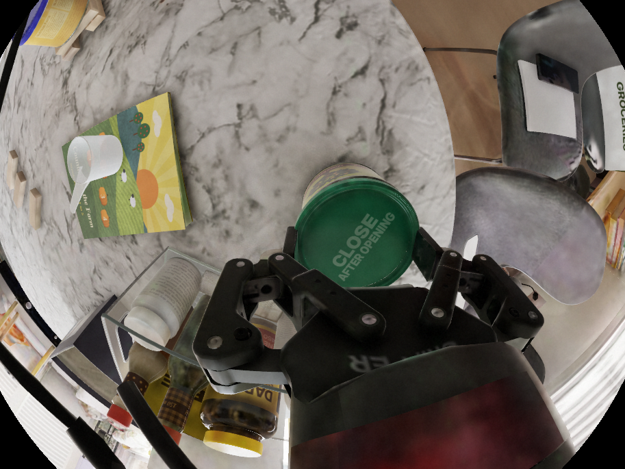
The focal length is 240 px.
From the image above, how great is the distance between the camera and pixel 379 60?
167mm

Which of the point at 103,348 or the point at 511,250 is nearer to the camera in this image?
the point at 103,348

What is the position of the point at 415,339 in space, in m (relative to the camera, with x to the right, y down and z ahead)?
(0.035, 0.036, 0.072)

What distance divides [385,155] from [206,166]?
0.167 metres

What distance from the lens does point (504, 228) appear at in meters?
0.506

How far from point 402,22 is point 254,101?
15.7 centimetres

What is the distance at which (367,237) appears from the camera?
0.514 ft

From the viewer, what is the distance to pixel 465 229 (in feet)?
1.871

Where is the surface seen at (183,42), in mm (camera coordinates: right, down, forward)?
(-122, -179, 153)

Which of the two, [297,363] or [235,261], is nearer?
[297,363]

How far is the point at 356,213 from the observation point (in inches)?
5.86

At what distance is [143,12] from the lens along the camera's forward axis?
0.422 feet

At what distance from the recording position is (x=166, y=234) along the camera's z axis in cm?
24.0

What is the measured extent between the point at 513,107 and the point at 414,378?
28.32 inches

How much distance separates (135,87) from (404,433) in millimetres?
300

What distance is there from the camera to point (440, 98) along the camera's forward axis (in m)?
0.179

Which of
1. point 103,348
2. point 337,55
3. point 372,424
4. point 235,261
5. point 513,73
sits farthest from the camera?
point 513,73

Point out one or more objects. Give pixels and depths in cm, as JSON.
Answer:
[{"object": "measuring cup", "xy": [87, 159], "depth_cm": 16.9}, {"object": "thin white slab", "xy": [554, 113], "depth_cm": 38.2}, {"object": "black rectangular slab", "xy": [540, 78], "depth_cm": 33.7}]
